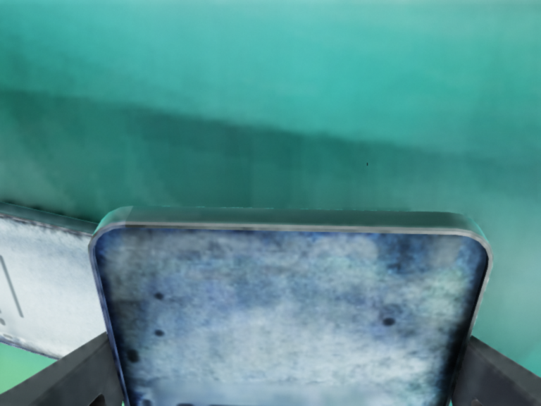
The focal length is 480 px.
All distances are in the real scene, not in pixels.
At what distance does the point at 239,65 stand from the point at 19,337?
0.544ft

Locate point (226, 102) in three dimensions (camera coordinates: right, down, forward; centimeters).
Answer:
(-1.2, -2.7, 13.0)

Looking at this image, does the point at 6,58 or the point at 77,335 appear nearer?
the point at 6,58

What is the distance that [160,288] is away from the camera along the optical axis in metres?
0.097

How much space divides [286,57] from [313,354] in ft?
0.231

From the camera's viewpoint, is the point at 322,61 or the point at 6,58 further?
the point at 6,58

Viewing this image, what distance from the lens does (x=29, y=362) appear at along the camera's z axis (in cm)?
23.9

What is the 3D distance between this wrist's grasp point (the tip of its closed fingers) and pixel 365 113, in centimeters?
6.1

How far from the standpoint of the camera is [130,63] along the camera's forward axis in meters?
0.133

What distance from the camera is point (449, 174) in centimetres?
12.2

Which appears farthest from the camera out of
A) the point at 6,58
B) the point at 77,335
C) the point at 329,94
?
the point at 77,335

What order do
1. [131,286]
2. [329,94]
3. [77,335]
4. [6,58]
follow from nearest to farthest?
[131,286] → [329,94] → [6,58] → [77,335]

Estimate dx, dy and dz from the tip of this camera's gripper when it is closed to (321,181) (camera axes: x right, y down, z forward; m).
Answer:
(0.011, -0.041, 0.019)

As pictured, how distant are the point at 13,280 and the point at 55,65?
0.096m

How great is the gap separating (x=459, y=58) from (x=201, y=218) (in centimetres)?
6.7

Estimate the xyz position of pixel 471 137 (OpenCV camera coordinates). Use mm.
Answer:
(48, -16, 115)

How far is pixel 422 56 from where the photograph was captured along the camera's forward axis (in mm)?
109

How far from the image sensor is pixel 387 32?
0.357 ft

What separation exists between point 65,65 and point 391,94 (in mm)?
93

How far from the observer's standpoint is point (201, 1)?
118mm

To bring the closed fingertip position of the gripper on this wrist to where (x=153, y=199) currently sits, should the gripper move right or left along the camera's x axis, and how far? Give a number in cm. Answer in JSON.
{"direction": "left", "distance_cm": 4.1}

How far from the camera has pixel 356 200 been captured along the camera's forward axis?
134 mm

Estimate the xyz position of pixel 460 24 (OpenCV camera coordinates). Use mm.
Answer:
(41, -38, 104)

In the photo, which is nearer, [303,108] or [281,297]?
[281,297]

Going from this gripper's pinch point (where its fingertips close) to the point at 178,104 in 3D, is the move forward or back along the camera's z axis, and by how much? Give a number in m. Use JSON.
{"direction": "forward", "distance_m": 0.021}

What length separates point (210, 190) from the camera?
14.7 cm

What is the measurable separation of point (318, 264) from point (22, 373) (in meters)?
0.219
